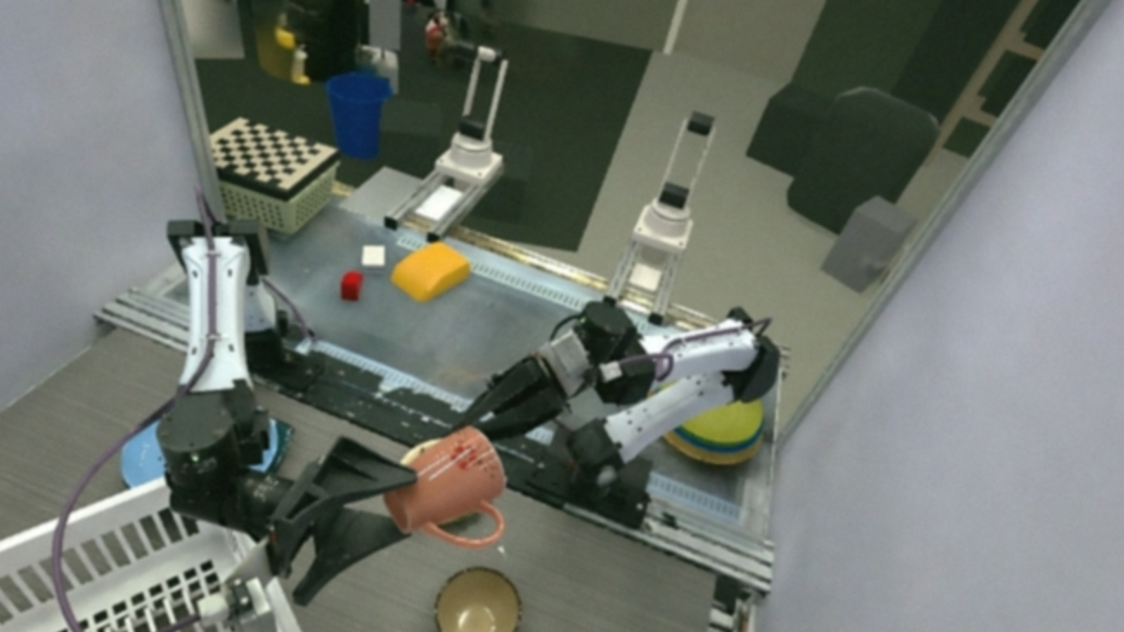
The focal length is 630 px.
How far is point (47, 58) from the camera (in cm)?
89.3
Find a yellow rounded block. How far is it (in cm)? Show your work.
Location: (426, 270)
Edge pixels: (400, 288), (459, 254)
Apparent size = √((459 - 400)² + (288 - 254)²) = 68 px
Real size ≈ 14.4 cm
Depth = focal length · real size / apparent size = 630 · 14.4 / 68 = 133.4 cm
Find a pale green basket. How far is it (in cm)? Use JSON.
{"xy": [283, 213], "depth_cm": 131.6}
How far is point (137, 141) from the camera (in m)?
1.083
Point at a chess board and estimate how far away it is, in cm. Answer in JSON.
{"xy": [265, 156], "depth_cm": 134.1}
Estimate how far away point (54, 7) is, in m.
0.878
